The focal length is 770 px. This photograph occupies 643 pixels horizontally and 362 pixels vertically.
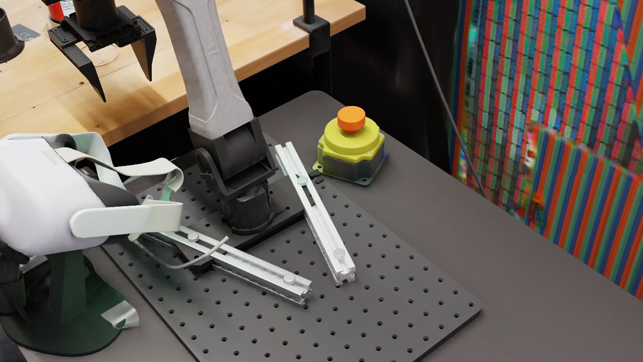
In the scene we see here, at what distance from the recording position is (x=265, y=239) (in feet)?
3.340

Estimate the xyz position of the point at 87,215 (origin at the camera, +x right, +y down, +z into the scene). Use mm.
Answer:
(-243, 36, 803)

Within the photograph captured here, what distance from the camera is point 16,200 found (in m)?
0.794

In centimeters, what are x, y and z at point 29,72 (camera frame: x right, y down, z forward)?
(-50.5, -18.8, 133.7)

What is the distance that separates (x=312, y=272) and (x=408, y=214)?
17.2cm

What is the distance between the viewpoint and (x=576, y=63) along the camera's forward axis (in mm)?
1472

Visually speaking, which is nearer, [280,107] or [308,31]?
[280,107]

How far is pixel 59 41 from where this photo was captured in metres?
1.116

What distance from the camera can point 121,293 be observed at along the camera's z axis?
97.5cm

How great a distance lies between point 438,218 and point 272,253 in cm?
23.3

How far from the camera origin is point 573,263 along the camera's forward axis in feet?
3.227

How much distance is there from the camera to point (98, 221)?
815 millimetres

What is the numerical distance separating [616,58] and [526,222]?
1.669 ft

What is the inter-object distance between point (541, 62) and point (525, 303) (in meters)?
0.732

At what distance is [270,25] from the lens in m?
1.423

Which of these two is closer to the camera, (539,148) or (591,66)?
(591,66)

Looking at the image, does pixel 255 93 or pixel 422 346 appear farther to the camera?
pixel 255 93
